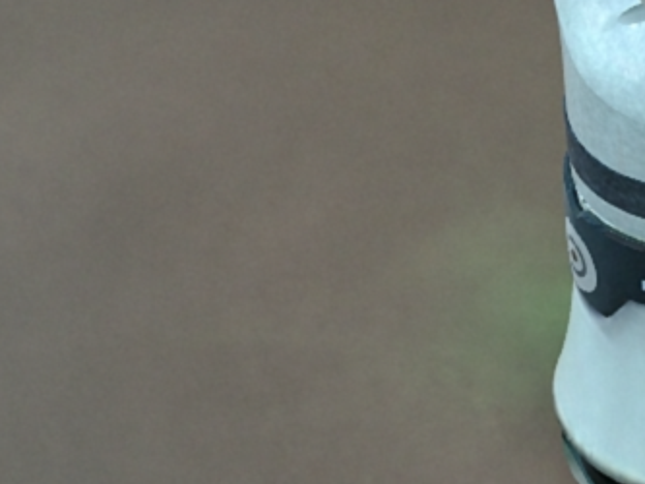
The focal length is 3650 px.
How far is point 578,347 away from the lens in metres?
1.630

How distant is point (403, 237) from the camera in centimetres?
181.4

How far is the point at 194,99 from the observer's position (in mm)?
1908

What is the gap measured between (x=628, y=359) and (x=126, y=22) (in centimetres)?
46.9

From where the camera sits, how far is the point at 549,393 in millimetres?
1722

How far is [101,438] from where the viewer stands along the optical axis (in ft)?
5.682

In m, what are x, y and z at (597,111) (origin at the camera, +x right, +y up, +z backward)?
(0.114, 0.054, -1.512)

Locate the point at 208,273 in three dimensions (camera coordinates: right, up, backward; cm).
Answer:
(-5.6, -1.6, -180.9)

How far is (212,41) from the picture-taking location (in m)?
1.942

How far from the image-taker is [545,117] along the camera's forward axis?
1869mm

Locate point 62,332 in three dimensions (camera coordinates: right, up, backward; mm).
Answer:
(-127, -44, -1789)

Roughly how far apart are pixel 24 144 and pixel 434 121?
213mm

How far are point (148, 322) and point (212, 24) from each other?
228mm

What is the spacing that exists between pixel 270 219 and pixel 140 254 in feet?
0.221

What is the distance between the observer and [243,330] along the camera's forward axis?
5.828 feet

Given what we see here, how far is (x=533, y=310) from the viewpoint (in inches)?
69.50
